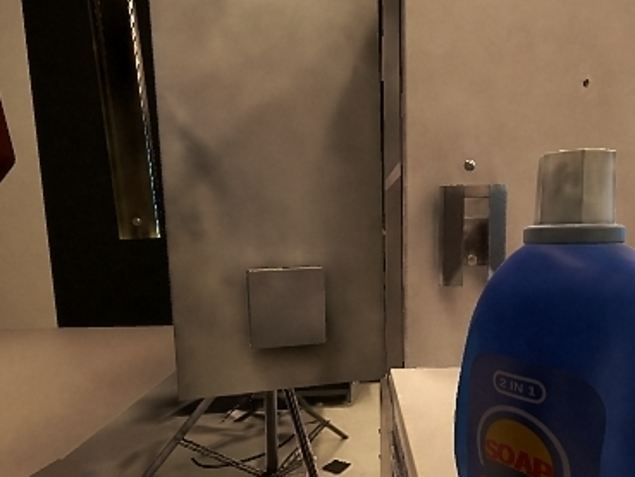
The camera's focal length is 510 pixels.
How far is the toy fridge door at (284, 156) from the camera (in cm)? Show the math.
Real size ≈ 24.8 cm
Edge pixels: (161, 166), (380, 150)
Size in pixels = √((380 - 161)² + (166 - 150)²) = 220 px
Depth = focal length · real size / size in pixels = 510 · 24.8 / 220 = 57.5 cm
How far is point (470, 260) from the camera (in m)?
0.38
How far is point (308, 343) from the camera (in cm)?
60.2
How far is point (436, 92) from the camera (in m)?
0.37
